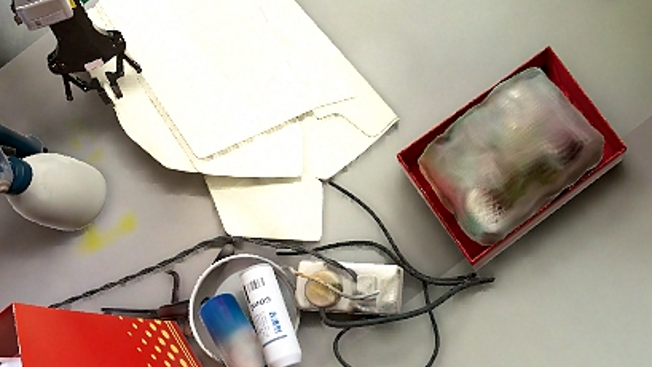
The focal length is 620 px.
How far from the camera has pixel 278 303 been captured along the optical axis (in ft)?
2.299

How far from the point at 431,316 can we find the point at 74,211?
17.78 inches

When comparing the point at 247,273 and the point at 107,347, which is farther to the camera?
the point at 247,273

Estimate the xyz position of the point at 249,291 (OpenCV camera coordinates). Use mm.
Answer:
(-83, 121, 709)

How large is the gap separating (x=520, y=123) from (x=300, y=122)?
0.278 m

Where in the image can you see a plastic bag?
(469, 173)

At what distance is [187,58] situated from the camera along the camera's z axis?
0.835 meters

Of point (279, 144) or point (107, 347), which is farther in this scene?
point (279, 144)

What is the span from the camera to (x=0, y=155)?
28.09 inches

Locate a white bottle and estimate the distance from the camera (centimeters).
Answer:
(279, 353), 67.2 centimeters

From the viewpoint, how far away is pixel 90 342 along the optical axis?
593mm

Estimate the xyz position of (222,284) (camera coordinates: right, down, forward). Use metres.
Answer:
(-0.121, 0.122, 0.762)

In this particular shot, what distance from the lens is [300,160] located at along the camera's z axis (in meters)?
0.763

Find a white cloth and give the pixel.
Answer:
[238,96]

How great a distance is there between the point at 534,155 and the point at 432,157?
11.0 cm

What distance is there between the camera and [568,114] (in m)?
0.624

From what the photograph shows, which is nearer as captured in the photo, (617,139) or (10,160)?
(617,139)

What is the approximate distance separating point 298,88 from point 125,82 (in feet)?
0.746

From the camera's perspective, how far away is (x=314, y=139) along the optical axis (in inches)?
30.32

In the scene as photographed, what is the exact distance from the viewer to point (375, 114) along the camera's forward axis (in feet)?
2.467
